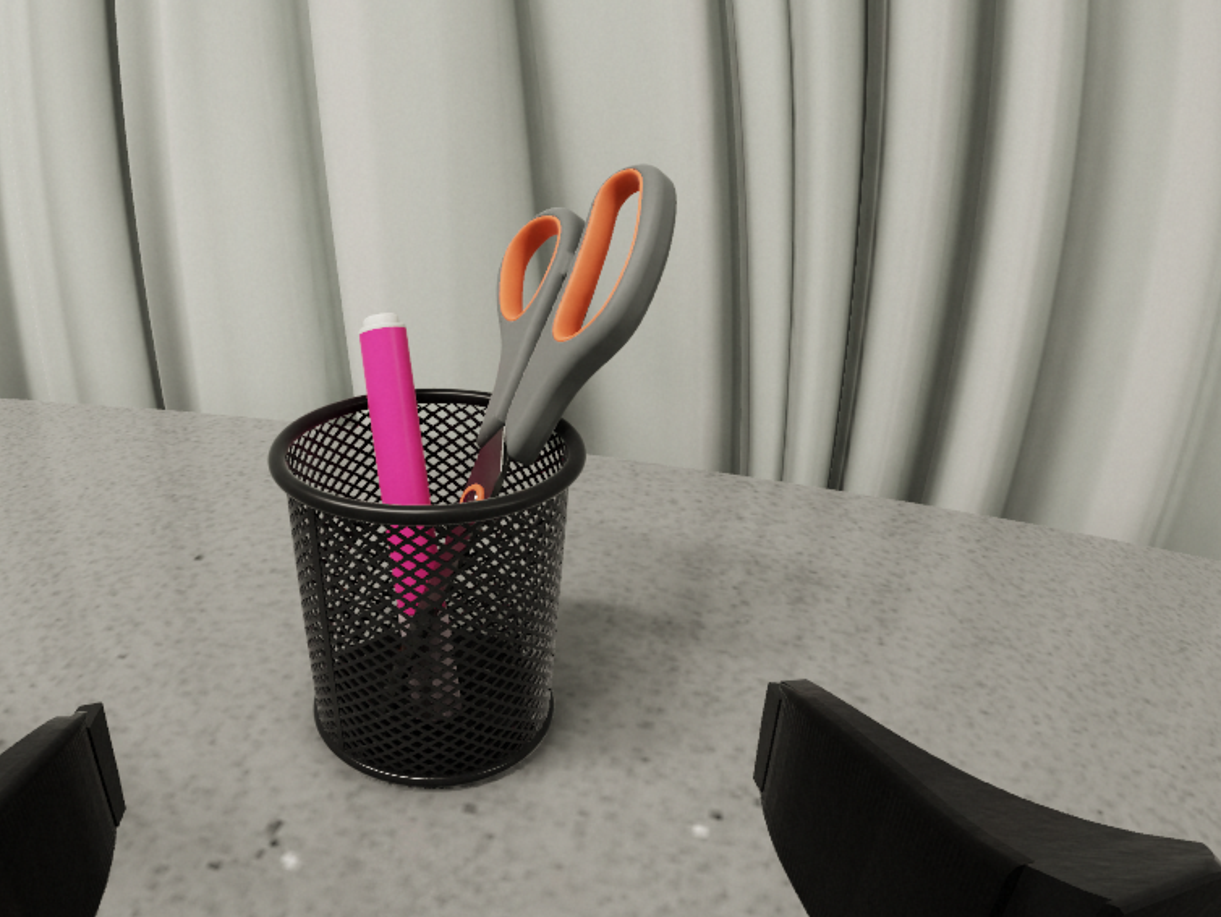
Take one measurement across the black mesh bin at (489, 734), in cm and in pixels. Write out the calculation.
True size ~ 13.1 cm
Opposite edges: (426, 388), (426, 786)
Size in pixels = 786 - 388 = 398 px
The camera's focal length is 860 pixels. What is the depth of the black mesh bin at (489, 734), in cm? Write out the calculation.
Depth = focal length * true size / size in pixels = 860 * 13.1 / 398 = 28.3 cm
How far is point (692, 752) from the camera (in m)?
0.278
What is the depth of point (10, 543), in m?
0.394
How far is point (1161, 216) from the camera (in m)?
0.342
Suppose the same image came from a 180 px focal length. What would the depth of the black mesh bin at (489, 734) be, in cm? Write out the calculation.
Depth = focal length * true size / size in pixels = 180 * 13.1 / 398 = 5.9 cm
